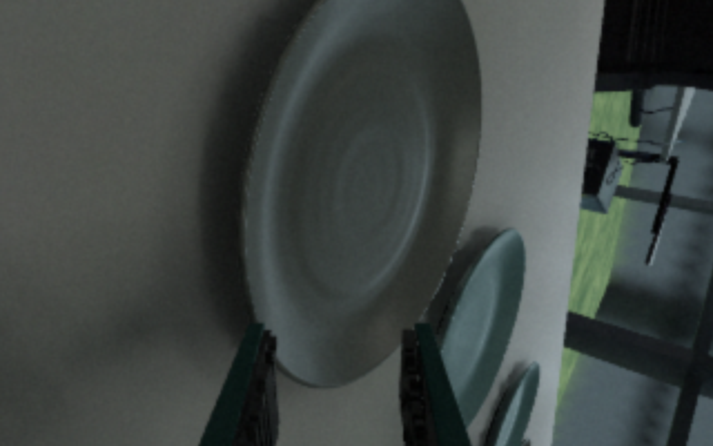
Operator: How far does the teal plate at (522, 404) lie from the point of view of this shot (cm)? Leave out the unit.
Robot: 68.8
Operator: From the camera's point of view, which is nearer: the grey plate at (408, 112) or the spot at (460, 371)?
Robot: grey plate at (408, 112)
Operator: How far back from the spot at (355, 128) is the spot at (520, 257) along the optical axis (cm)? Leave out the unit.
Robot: 23.1
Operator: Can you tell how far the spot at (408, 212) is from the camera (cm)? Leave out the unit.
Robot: 26.5
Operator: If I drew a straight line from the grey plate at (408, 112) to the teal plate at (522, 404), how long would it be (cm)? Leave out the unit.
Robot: 58.2
